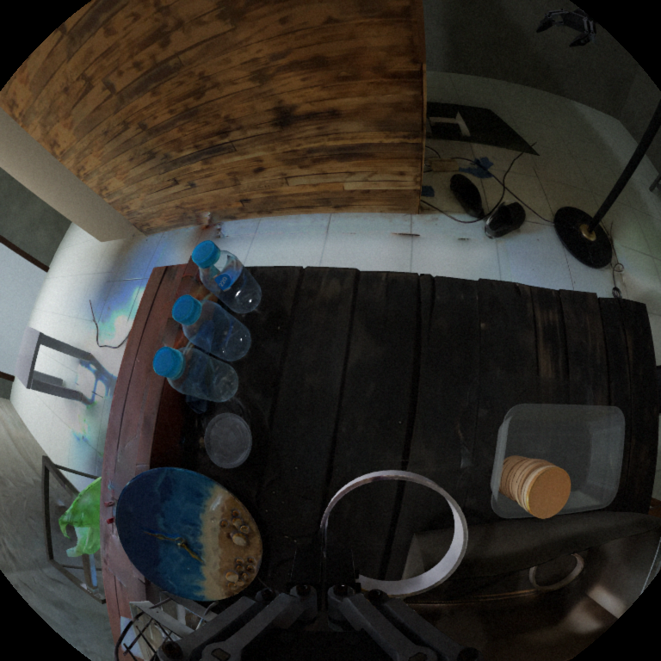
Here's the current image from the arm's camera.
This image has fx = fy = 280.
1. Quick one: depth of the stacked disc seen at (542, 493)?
The depth is 160mm.
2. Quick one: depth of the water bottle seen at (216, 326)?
The depth is 291mm.
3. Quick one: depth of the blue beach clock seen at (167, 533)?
The depth is 244mm.
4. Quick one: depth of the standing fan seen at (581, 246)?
The depth is 984mm.
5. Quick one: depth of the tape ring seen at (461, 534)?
The depth is 115mm.
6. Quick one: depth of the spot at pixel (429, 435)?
The depth is 287mm.
